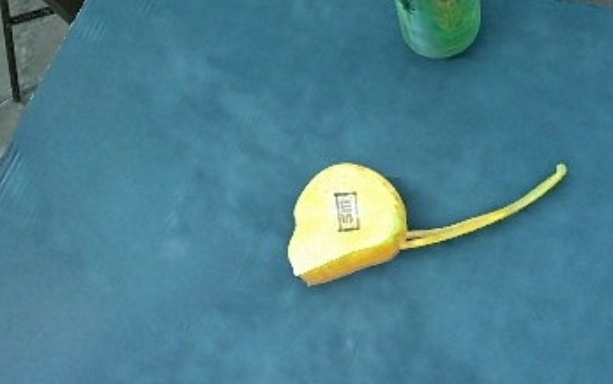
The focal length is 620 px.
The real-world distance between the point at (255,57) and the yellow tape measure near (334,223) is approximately 175 mm.
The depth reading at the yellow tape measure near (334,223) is 397 mm.
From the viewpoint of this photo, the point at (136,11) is 557 mm away.
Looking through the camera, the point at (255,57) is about 508 mm away.
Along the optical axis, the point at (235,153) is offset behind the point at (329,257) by 89 mm.
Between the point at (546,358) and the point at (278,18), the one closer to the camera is the point at (546,358).
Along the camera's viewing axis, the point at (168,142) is 501 mm out.
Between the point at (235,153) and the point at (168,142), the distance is 56 mm.
